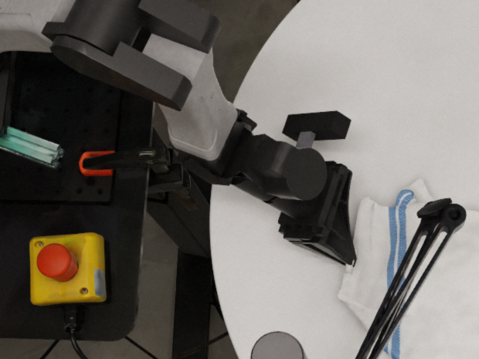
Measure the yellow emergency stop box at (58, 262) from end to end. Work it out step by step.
Physical size ≈ 4.5 cm
Edge pixels: (38, 252), (75, 271)
Size in pixels = √((75 - 38)² + (271 - 252)²) = 42 px
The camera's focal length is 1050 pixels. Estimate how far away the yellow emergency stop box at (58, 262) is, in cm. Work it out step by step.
Distance = focal length · physical size / size in pixels = 1050 · 4.5 / 42 = 112.5 cm
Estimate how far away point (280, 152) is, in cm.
111.4
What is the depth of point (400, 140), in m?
1.373
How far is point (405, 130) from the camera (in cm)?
137.6
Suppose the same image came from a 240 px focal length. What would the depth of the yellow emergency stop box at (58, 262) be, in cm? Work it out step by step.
Distance = focal length · physical size / size in pixels = 240 · 4.5 / 42 = 25.7 cm
